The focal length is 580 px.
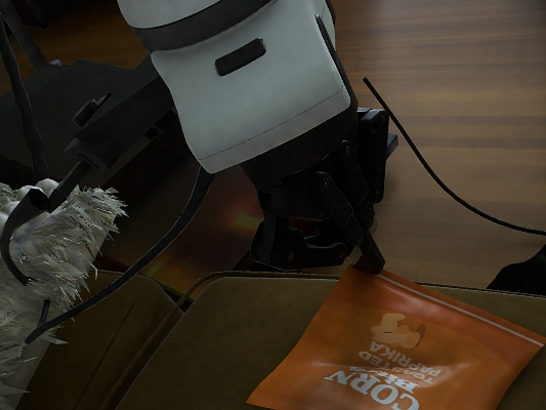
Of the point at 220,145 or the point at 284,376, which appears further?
the point at 284,376

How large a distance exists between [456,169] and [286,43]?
102.1cm

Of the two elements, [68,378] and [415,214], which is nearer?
[68,378]

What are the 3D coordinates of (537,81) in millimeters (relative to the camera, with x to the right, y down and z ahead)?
(596, -279, 1318)

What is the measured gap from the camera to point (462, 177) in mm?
1154

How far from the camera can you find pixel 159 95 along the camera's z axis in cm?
30.3

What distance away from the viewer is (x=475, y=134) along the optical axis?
48.69 inches

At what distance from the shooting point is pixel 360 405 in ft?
1.075

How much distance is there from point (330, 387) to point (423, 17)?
151.0cm

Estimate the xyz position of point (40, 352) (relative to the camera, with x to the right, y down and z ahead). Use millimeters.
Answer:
(-149, 94, 364)

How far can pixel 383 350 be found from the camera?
363 mm

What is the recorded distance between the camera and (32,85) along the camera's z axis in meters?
1.649

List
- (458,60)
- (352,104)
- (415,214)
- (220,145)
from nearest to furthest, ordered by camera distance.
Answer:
(220,145) → (352,104) → (415,214) → (458,60)

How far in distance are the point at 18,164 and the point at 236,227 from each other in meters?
0.504

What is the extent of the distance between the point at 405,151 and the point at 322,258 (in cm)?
96.5

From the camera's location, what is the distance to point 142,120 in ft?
1.001

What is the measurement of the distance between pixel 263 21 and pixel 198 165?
3.143ft

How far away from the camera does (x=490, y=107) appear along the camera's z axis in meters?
1.292

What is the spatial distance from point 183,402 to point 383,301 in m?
0.151

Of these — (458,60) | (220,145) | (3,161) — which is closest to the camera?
(220,145)

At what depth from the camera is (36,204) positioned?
30.3cm

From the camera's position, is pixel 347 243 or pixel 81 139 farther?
pixel 347 243

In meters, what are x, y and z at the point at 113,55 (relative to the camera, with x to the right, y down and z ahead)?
(-0.560, -0.522, 2.003)
